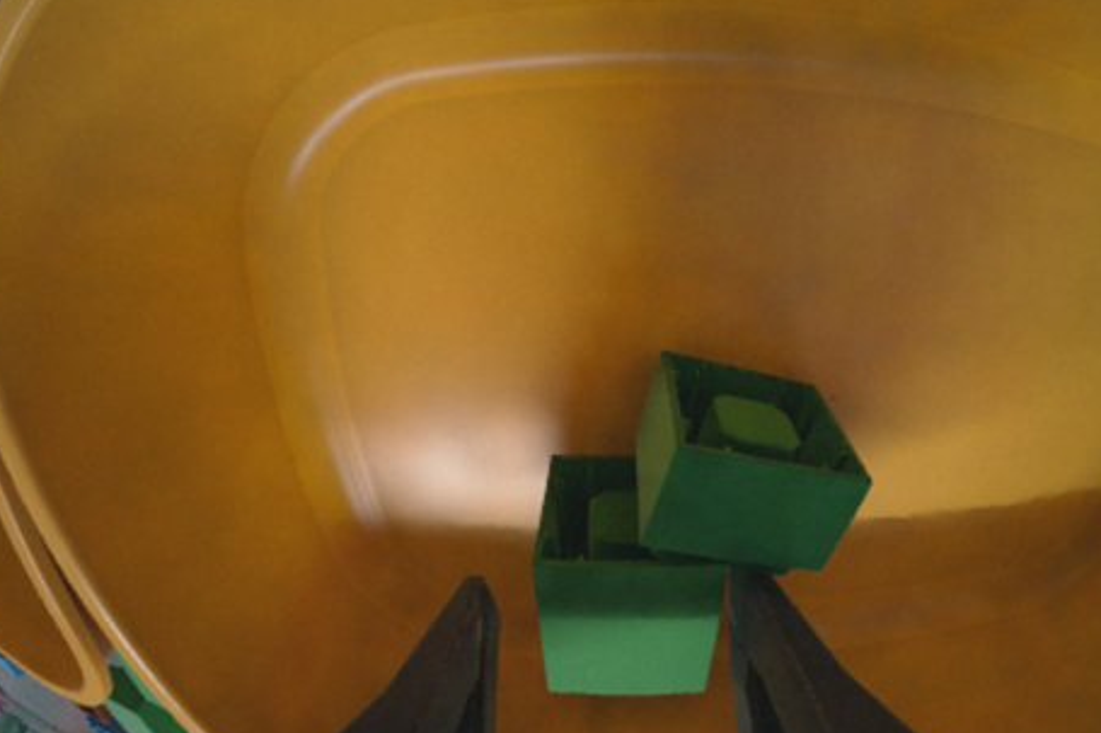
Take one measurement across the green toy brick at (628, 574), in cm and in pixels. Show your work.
Real span ≈ 3.1 cm
Edge pixels: (532, 574), (727, 574)
Apparent span = 727 - 532 = 195 px
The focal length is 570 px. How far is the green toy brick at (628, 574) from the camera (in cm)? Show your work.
Distance from the camera = focal length * real span / apparent span = 570 * 3.1 / 195 = 9.1 cm
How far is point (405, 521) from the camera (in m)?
0.127
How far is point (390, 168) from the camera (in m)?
0.092
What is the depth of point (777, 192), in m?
0.090
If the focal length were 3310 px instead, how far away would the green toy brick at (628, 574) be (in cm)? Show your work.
Distance from the camera = focal length * real span / apparent span = 3310 * 3.1 / 195 = 52.6 cm
